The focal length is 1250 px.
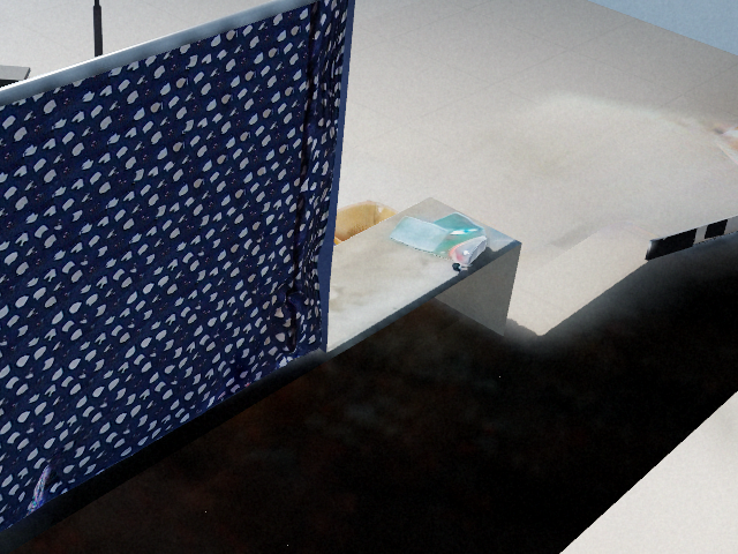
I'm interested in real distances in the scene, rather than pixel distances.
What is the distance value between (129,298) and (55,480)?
1.892 feet

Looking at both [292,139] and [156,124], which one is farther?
[292,139]

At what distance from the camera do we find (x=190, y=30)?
10.256 ft

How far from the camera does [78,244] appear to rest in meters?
3.179

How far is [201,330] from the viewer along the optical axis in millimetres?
3720

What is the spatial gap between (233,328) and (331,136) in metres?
0.658

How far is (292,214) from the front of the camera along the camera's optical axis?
3.831 meters

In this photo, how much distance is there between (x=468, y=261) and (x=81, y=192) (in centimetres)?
201.3

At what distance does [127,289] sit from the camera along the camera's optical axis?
11.136ft

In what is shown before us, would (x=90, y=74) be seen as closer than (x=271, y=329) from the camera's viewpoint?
Yes

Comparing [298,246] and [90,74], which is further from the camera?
[298,246]

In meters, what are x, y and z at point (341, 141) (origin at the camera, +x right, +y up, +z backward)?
(-0.083, 0.412, -3.814)

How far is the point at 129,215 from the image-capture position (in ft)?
10.747

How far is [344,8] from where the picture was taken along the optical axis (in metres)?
3.586

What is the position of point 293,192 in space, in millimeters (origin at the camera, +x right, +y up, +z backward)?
(-228, 256, -3781)

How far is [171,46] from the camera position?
3084 mm

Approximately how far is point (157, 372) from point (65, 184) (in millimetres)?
790
